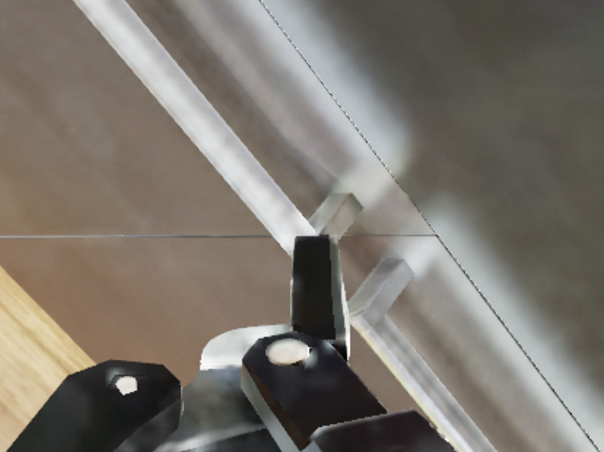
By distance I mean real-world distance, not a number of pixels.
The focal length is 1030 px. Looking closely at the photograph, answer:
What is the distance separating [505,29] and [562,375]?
17.8 centimetres

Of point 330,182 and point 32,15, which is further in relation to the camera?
point 32,15

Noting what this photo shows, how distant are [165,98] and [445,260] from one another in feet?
0.41

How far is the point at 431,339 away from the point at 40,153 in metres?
0.28

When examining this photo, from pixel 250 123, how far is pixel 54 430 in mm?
314

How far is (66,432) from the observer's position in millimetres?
109

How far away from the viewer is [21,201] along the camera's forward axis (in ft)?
2.37

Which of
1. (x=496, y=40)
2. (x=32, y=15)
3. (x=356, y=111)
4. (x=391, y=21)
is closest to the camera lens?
(x=496, y=40)

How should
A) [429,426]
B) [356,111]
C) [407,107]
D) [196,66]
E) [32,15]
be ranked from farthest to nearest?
[32,15], [196,66], [356,111], [407,107], [429,426]

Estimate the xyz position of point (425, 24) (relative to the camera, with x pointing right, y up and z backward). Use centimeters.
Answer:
(3.6, 5.9, -29.9)

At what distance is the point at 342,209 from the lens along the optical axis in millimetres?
404

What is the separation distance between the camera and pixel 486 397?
468mm

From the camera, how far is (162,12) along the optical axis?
39.4 cm

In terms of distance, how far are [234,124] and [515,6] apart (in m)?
0.18

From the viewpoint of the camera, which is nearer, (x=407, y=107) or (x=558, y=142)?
(x=558, y=142)

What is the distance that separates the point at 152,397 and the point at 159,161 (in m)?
0.40

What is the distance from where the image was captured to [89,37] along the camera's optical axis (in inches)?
17.80

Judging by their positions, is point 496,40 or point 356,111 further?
point 356,111

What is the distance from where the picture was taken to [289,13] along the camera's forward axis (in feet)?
1.11

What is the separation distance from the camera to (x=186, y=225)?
0.55m

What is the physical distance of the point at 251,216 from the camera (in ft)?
1.60

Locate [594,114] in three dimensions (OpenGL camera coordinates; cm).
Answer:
(8.1, 3.1, -28.1)

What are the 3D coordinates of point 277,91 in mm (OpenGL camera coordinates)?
(-9, 51, -384)
